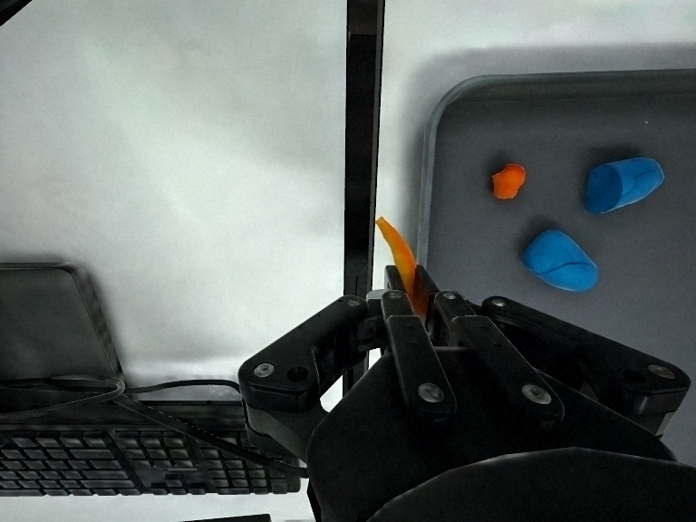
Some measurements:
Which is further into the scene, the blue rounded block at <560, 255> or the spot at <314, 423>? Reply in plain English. The blue rounded block at <560, 255>, by depth.
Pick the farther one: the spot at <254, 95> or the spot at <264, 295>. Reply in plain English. The spot at <264, 295> is further.
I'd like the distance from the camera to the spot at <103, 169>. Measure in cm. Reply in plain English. About 19.9 cm.
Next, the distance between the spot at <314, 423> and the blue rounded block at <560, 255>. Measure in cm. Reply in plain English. That's roughly 20.5 cm.
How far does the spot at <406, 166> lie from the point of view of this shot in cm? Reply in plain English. 19.6 cm or so.
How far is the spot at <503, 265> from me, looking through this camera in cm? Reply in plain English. About 22.2 cm from the camera.
